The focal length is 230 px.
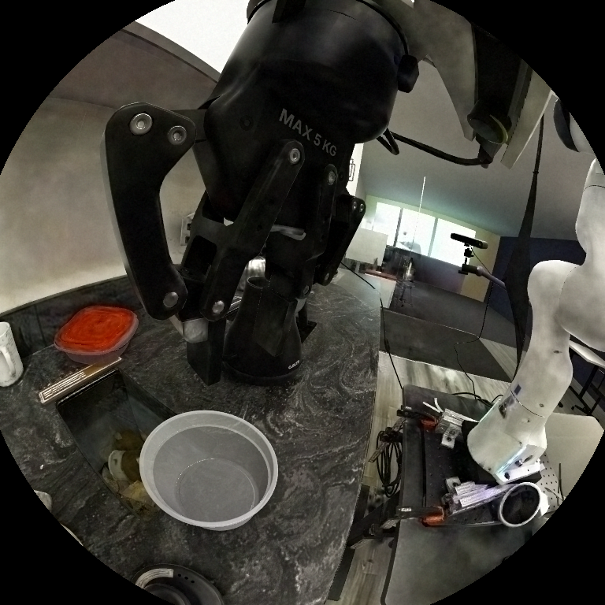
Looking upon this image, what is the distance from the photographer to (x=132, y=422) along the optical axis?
1.314 ft

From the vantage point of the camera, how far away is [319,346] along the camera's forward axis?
51.1 centimetres

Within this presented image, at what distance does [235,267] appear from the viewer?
0.240ft

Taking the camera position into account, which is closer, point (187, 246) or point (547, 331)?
point (187, 246)

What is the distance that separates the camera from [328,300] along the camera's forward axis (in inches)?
33.12

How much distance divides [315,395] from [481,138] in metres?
0.381

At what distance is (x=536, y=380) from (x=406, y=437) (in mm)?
307

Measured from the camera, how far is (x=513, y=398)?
0.242 m

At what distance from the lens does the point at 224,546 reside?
0.110 meters

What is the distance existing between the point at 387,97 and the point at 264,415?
34.6cm

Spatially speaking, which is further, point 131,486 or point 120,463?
point 120,463

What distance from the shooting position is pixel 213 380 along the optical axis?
3.66 inches

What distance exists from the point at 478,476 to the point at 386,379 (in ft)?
5.601

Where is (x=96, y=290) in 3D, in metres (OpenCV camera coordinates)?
(-0.466, -0.028, 0.361)

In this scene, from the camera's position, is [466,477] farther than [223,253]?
Yes

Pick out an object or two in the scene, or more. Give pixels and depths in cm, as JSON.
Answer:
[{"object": "red lidded container", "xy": [85, 357], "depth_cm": 25.0}, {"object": "translucent plastic tub", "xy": [215, 468], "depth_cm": 19.3}]

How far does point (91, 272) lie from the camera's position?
1.159 ft

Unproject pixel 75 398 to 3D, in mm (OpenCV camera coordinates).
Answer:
(-364, 153, 206)
